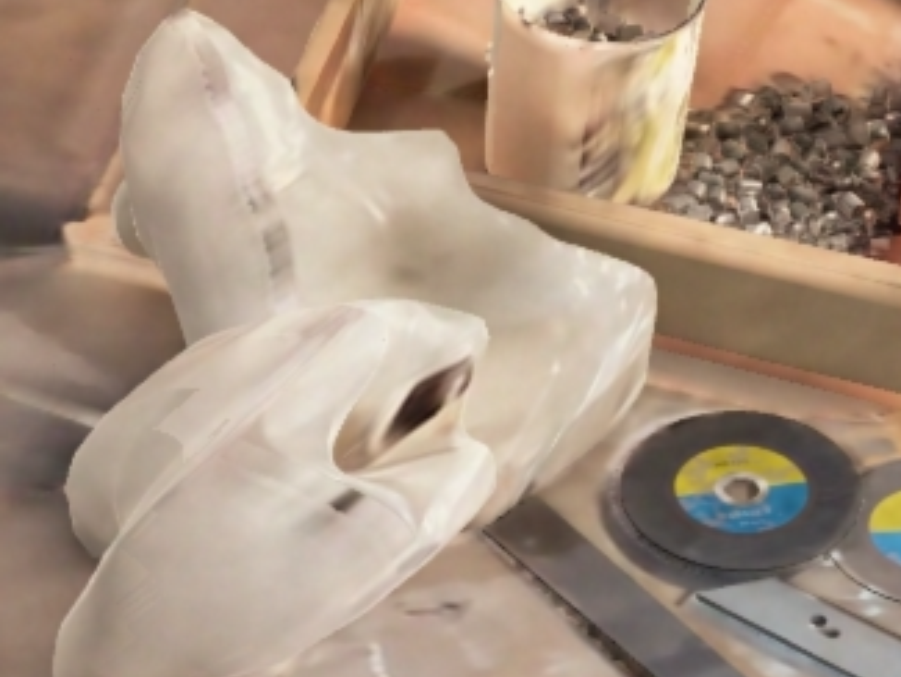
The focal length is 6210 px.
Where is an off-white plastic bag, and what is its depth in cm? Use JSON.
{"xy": [242, 439], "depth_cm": 255.4}
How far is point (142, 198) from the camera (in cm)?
275.9
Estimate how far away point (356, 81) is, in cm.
293.2
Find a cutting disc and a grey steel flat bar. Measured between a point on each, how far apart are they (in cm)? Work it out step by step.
Cutting disc: pixel (805, 484), depth ≈ 276.3 cm
Grey steel flat bar: pixel (885, 653), depth ≈ 268.0 cm
Gap across the image ≈ 7.6 cm
Depth gap = 276.3 - 268.0 = 8.3 cm
Straight-line distance = sqrt(gap across the image^2 + depth gap^2) = sqrt(7.6^2 + 8.3^2) = 11.3 cm
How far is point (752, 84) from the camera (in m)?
2.982
